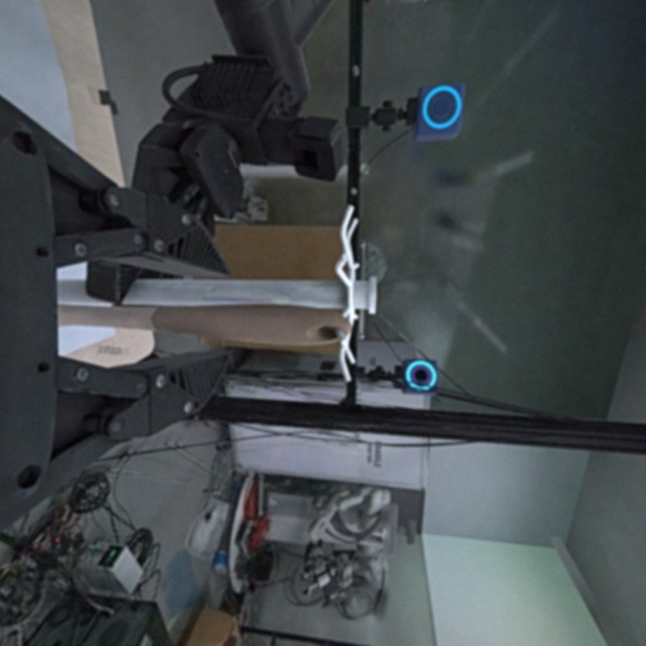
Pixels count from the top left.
For the fingers to line up with the white utensil stand at <326, 297>, the hand should shift 6.6 cm right.
To point right at the spot at <181, 157>, I need to shift 5.4 cm left and 13.1 cm up.
The spot at <214, 183> is located 14.8 cm from the end effector's fingertips.
